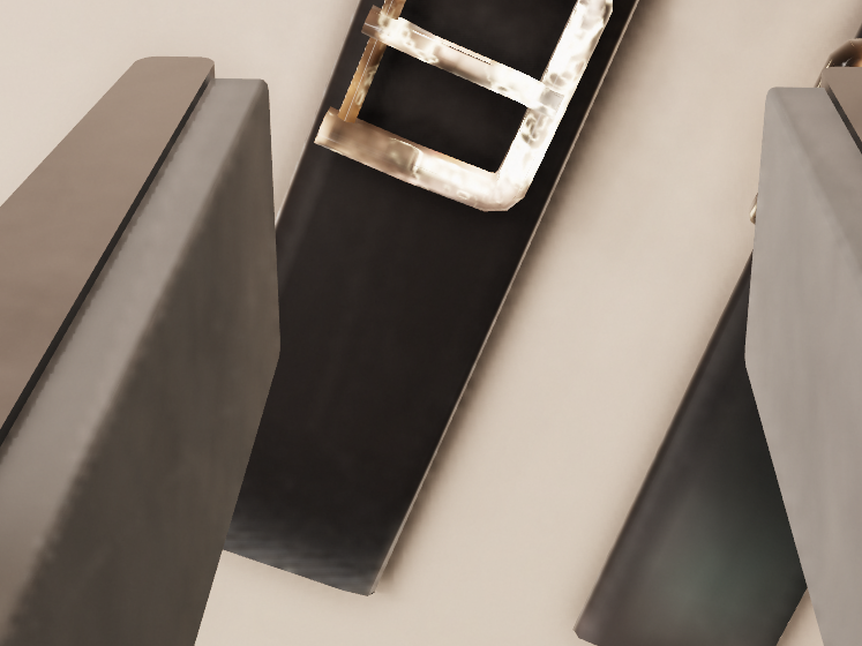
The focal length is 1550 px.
I want to know the distance between the gripper fingertips and the buckle at 552,92.
Answer: 4.2cm
Along the tool's pointing axis, how far past the tip is the point at 392,478?
Answer: 4.7cm
to point at the point at 392,478 how must the gripper move in left right and up down
Answer: 1.1cm to the left, then 4.8cm down
